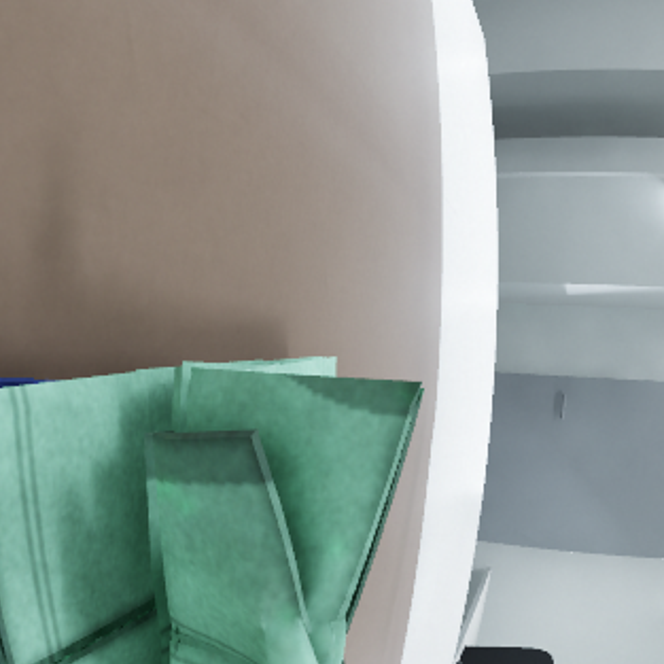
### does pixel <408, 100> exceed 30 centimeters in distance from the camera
yes

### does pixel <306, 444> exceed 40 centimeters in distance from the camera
no

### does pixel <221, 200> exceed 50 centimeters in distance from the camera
no

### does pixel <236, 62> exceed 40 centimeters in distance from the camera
no

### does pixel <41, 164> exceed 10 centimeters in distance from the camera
yes

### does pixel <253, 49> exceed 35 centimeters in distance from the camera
no

